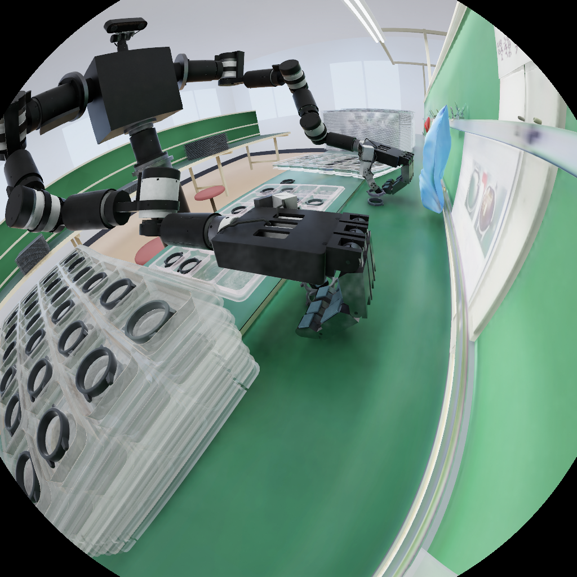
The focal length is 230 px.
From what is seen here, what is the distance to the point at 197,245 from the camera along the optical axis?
0.914 feet

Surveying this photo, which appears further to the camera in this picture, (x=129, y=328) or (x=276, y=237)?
(x=276, y=237)

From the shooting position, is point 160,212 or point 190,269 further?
point 190,269

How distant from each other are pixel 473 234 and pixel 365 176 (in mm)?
391

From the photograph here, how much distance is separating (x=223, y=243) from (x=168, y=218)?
5.27 inches

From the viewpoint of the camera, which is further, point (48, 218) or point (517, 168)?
point (48, 218)

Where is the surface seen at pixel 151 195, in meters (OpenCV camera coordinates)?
(-0.203, -0.138, 0.281)

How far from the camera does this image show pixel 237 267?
236 millimetres

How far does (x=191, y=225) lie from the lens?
0.268 meters

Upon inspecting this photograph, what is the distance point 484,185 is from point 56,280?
0.778 m

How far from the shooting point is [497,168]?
6.53 inches

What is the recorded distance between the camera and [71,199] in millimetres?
260

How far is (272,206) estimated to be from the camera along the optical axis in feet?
1.013

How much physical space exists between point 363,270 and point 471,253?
20.9 centimetres

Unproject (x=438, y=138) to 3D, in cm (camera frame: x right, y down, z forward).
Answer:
(32.0, -32.0, 34.5)

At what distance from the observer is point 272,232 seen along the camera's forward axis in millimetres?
245

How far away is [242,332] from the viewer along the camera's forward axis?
1.136 feet
